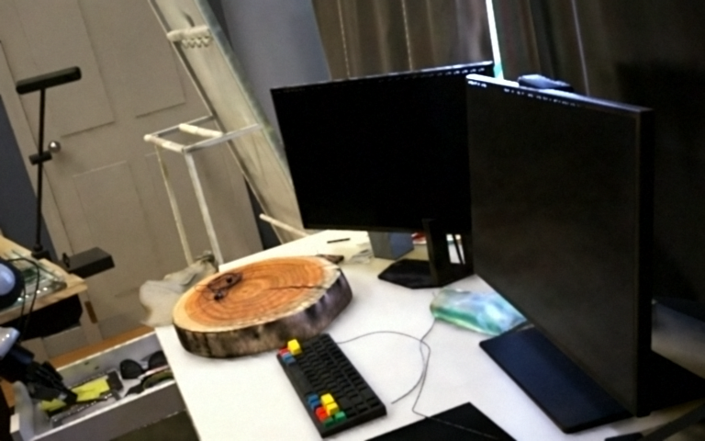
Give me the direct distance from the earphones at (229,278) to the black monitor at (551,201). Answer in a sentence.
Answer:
The distance is about 0.82 metres.
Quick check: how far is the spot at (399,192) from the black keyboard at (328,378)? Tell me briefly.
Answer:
Around 0.45 metres.
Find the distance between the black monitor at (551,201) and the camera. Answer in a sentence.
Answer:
The black monitor at (551,201) sits about 1.04 metres away.
